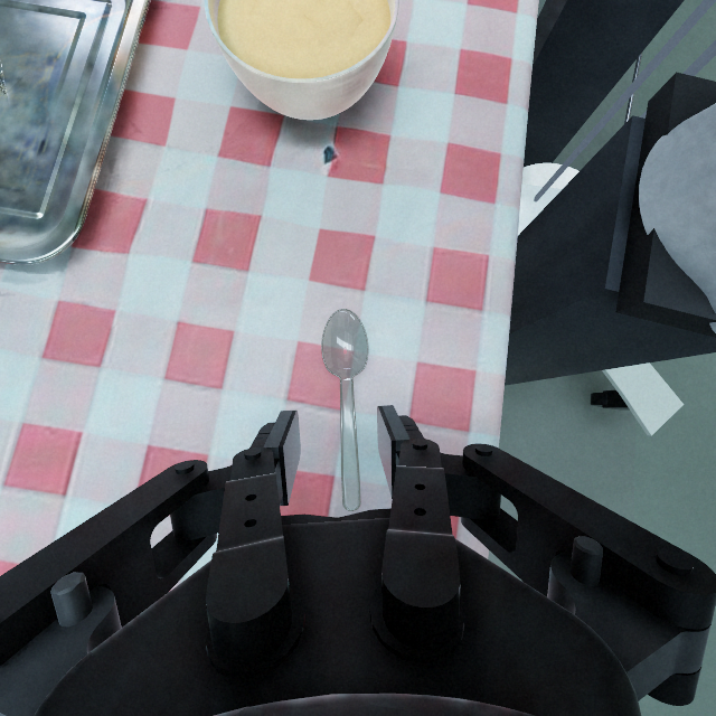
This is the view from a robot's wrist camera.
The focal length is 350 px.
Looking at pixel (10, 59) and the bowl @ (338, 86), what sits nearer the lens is the bowl @ (338, 86).
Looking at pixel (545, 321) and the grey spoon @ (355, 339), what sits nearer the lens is the grey spoon @ (355, 339).
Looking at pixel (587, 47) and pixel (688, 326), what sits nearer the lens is pixel (688, 326).
